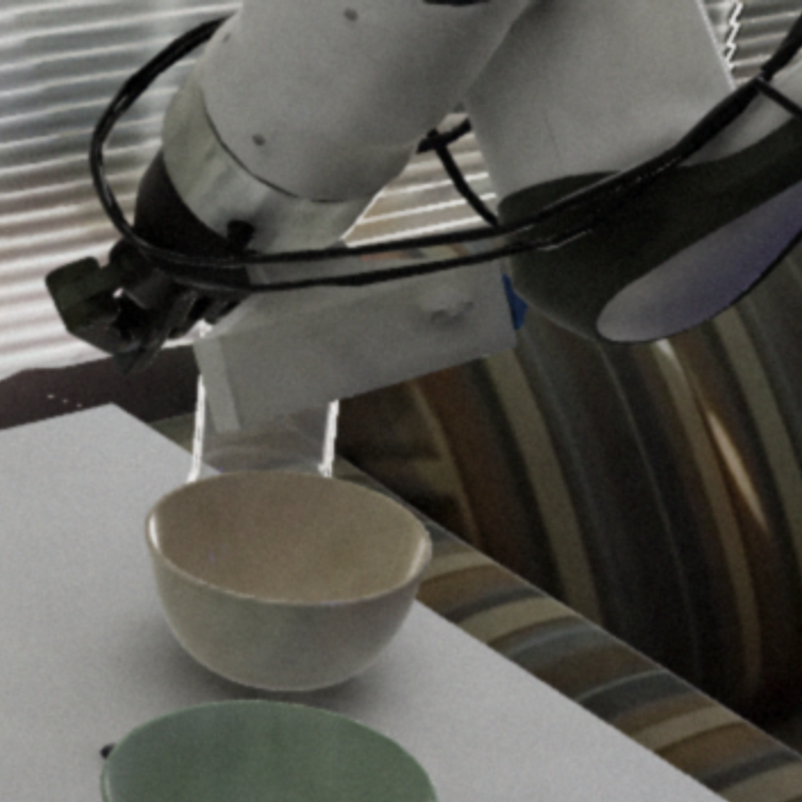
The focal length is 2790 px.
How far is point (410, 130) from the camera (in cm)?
100.6
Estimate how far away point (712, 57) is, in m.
1.009
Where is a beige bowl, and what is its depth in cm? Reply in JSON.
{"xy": [316, 557], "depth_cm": 152.2}
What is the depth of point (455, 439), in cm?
178.9
